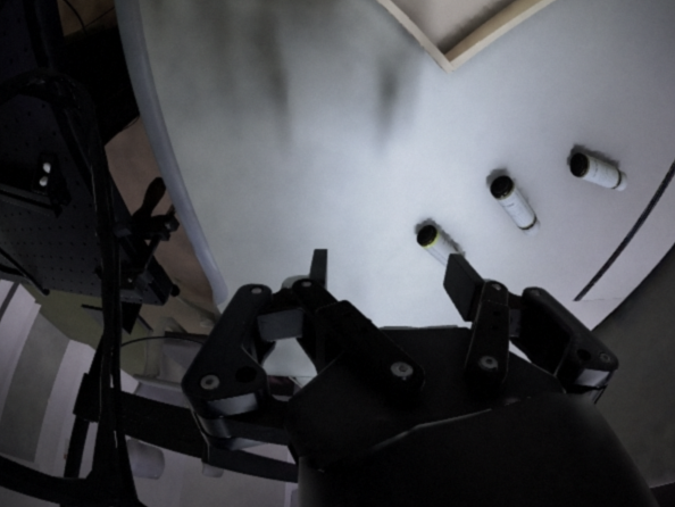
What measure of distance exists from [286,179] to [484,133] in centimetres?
17.7

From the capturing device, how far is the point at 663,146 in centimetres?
17.8

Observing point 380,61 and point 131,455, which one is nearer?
point 380,61

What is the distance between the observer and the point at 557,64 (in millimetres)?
158

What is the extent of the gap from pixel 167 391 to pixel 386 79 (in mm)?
1859

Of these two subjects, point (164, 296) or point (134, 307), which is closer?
point (164, 296)

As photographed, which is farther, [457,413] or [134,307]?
[134,307]

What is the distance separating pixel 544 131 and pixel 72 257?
581mm

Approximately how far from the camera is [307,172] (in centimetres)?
25.8

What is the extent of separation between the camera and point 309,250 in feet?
1.10

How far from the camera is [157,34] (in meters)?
0.16

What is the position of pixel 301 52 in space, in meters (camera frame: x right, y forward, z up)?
(-0.026, 0.179, 0.141)

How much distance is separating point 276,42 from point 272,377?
0.69m

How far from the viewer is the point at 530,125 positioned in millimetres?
203

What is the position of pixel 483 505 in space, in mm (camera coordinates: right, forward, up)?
(18, 25, -31)

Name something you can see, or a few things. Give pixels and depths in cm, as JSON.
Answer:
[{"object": "white bottle", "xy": [586, 171], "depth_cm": 20.1}]

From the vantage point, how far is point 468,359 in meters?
0.07

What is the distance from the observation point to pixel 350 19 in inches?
6.27
